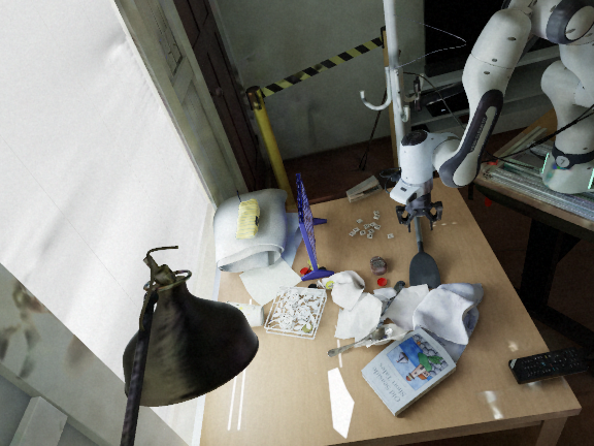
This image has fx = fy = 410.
Length of the straight line joining the book at (x=415, y=371) and the surface at (x=450, y=260)? Use cm.
Approximately 40 cm.
In this photo, does the black lamp at (x=194, y=332) lie less than 130 cm from the point the shot was taken from?
Yes.
Find the depth of the surface at (x=440, y=395). Use cm.
It's 100 cm away.
Can you tell how far the book at (x=415, y=371) is from the camera? Use cm.
Approximately 103 cm.
depth of the surface at (x=207, y=105)
Use cm.
Around 188 cm.
